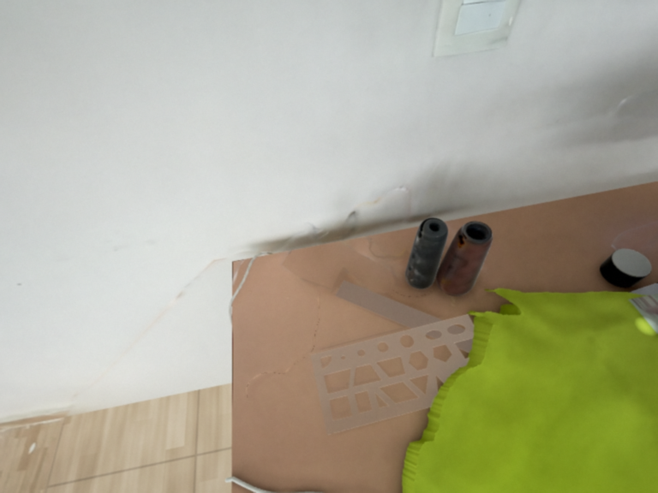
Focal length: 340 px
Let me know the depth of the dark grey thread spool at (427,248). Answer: 15.5 inches
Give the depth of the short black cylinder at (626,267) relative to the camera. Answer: 17.1 inches
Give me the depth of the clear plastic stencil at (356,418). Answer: 15.0 inches
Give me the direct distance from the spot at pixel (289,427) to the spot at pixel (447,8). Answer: 18.1 inches
